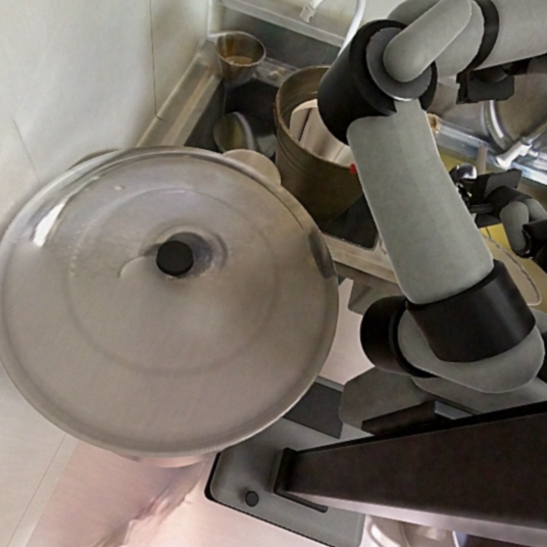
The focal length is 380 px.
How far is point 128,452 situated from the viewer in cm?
39.0

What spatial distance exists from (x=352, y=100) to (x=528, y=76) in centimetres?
86.8

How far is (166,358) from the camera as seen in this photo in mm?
437

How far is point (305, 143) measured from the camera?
91.2cm

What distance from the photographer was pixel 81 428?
1.292 feet

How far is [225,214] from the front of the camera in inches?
21.76

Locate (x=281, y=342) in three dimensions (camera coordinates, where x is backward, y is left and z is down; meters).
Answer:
(-0.490, -0.008, 0.089)

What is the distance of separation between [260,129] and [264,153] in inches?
2.71

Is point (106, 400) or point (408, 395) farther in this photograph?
point (408, 395)

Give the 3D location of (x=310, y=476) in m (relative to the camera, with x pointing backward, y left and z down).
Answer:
(-0.879, -0.084, 0.474)

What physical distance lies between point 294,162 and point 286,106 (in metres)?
0.170

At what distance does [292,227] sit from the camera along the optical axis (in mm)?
583

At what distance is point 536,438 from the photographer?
367mm

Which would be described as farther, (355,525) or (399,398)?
(355,525)

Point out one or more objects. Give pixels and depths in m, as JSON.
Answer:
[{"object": "small steel cup", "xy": [241, 51], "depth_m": 1.067}, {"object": "large round lid", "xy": [210, 268], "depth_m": 0.503}]

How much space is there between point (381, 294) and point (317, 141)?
41.1cm

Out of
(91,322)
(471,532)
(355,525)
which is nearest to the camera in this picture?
(91,322)

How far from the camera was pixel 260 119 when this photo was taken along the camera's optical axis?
1.145m
